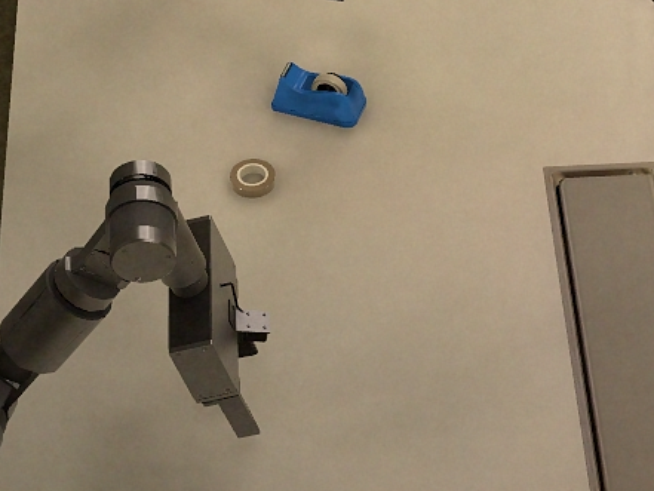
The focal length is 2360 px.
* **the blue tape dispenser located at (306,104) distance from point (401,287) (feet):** 1
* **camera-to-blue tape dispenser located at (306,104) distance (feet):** 9
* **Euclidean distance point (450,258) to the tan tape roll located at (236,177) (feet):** 1
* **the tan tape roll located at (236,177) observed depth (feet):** 9
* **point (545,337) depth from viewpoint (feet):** 8
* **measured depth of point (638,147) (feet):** 9
